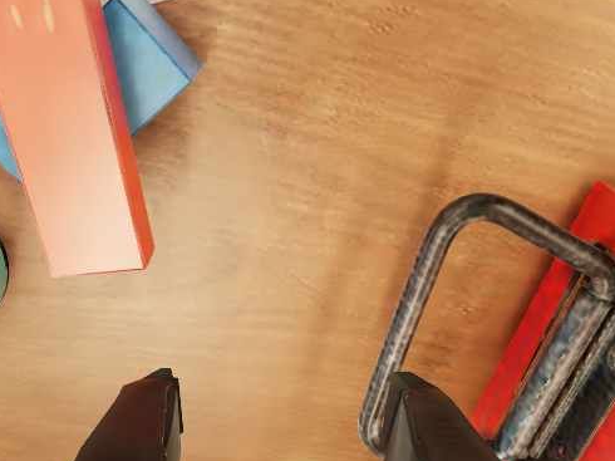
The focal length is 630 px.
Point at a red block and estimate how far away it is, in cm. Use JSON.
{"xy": [74, 163], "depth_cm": 16.8}
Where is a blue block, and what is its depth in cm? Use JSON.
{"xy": [165, 63], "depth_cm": 17.1}
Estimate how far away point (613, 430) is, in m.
0.179
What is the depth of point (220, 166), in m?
0.213
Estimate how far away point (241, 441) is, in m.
0.270
